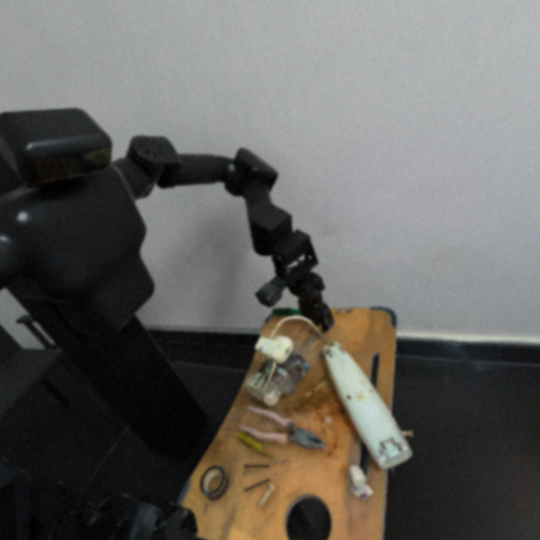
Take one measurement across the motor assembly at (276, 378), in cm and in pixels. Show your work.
Real span ≈ 15.3 cm
Edges: (270, 406), (287, 338)
Span in the image = sqrt((287 - 270)^2 + (406 - 338)^2) = 70 px
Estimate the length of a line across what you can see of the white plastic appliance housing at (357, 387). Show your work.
Real span ≈ 27.5 cm
Edges: (332, 344), (402, 461)
Span in the image = sqrt((402 - 332)^2 + (461 - 344)^2) = 136 px
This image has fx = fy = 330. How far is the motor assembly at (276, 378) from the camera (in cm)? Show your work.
Depth = focal length * real span / span in the image = 330 * 15.3 / 70 = 72.1 cm
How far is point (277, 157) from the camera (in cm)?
110.0
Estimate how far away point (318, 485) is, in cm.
59.5
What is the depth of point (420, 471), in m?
0.994
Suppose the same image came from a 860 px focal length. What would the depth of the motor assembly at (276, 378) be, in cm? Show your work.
Depth = focal length * real span / span in the image = 860 * 15.3 / 70 = 188.0 cm
